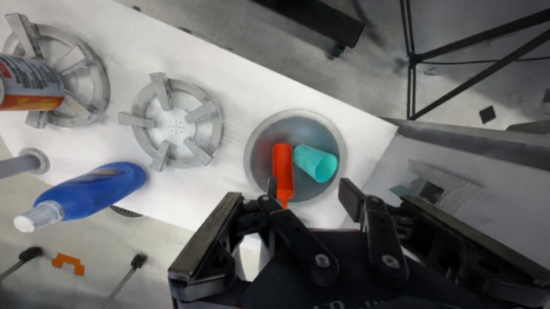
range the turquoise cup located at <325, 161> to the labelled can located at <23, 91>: 39 centimetres
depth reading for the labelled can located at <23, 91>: 19 centimetres
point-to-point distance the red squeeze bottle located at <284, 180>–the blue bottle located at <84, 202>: 25 centimetres
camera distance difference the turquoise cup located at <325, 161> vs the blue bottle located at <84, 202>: 11 centimetres
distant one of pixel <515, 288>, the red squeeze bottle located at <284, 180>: The red squeeze bottle located at <284, 180>
